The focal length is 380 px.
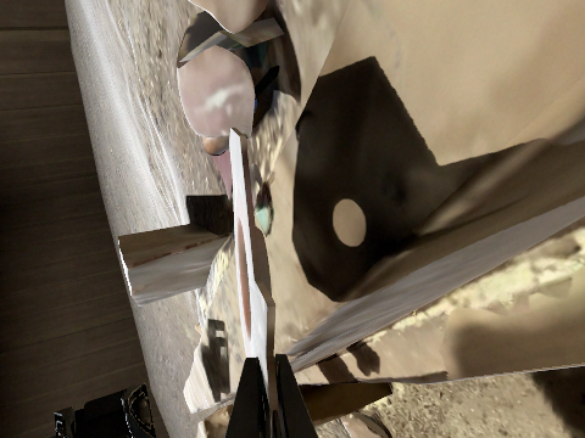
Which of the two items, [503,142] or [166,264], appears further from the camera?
[166,264]

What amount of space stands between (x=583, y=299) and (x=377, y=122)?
0.205 metres

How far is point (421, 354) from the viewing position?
15.61 inches

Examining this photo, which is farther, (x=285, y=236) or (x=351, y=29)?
(x=285, y=236)

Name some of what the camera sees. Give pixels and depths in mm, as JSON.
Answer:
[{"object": "brown wooden block", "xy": [188, 254], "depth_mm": 398}, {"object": "thin disc", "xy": [258, 276], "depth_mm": 108}]

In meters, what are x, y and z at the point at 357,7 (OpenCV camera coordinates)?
(0.021, -0.070, 0.127)

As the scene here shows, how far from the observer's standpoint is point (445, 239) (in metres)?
0.143

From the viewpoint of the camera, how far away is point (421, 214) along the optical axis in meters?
0.125

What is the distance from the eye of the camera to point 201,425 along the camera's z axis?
0.795 meters

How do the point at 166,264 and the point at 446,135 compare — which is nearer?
the point at 446,135

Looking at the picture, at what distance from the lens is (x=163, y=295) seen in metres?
0.559

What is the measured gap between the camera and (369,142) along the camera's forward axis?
139 millimetres

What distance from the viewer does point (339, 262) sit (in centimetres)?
17.5

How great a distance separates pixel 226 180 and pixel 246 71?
0.675 feet

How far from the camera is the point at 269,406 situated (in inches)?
3.66

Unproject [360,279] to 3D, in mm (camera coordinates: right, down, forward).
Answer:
(28, 25, 163)

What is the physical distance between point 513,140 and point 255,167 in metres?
0.144

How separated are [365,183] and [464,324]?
24.5 centimetres
